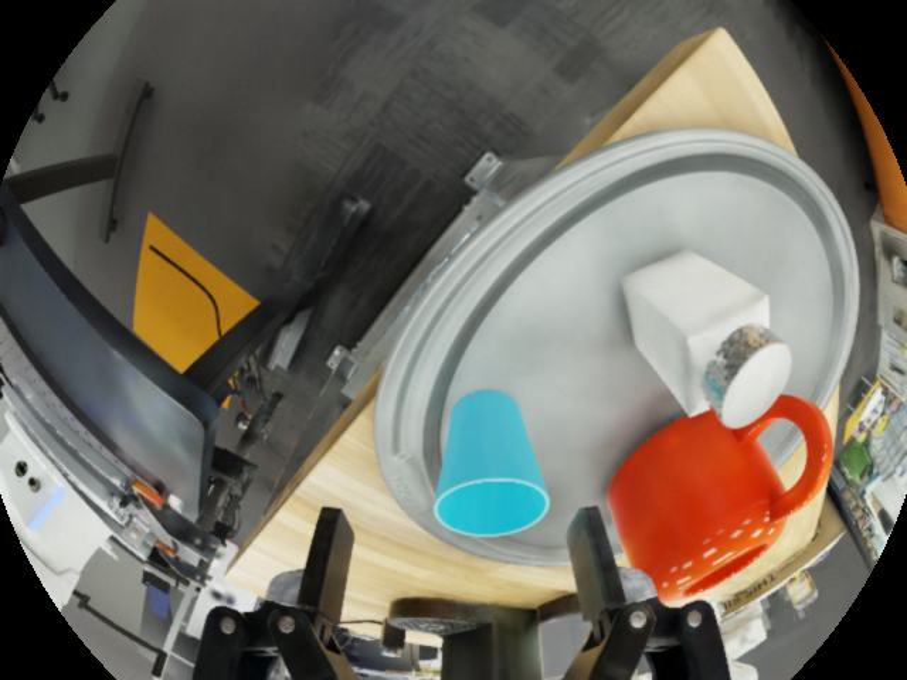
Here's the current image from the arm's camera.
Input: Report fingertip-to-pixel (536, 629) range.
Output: Around 0.400 m to pixel (536, 629).
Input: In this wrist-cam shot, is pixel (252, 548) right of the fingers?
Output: No.
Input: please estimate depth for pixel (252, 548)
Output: Close to 0.281 m.
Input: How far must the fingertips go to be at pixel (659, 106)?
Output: 0.167 m in a straight line.
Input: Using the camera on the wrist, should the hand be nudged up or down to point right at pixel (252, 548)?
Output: Down.
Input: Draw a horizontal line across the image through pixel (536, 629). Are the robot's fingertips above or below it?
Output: In the image, the robot's fingertips are above pixel (536, 629).
